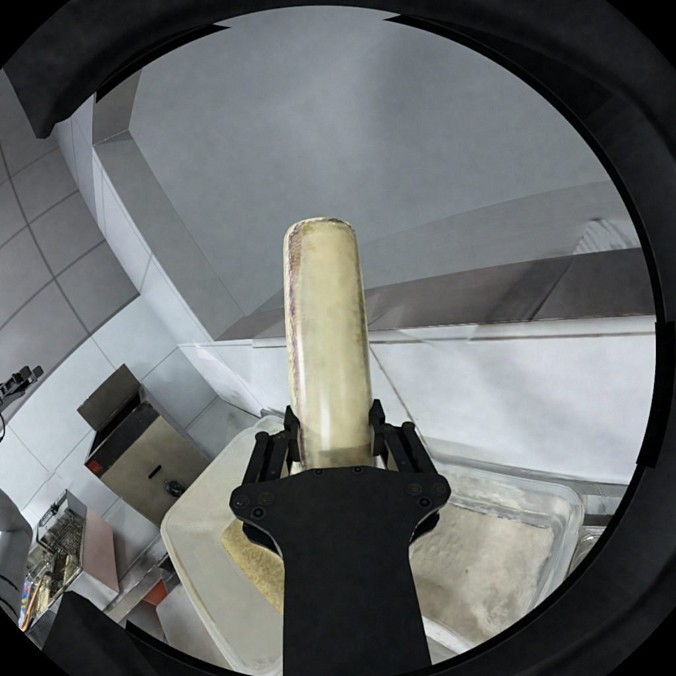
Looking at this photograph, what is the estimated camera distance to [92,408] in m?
0.843

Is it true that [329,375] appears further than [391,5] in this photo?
Yes

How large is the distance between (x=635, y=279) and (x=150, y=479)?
106.4cm

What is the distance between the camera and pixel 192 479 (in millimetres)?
772

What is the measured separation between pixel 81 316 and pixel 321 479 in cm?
137.4

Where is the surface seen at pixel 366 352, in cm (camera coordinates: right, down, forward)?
(1.6, 0.8, 16.6)

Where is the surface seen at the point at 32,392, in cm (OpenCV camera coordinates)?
(-128.9, 22.9, 75.9)

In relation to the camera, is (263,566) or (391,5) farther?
(263,566)

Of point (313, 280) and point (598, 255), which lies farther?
point (598, 255)

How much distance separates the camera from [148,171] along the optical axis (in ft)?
2.008

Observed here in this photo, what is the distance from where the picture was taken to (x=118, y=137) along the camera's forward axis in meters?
0.536

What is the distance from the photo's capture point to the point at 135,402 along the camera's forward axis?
101.9 cm

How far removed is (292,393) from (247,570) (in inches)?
14.65

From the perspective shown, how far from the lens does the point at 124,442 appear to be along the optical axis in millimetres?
652

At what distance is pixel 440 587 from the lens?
0.288m

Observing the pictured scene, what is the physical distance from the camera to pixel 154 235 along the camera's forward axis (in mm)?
643

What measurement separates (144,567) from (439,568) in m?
0.850

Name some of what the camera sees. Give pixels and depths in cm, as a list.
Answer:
- pale cream cylinder (321,404): 15.1 cm
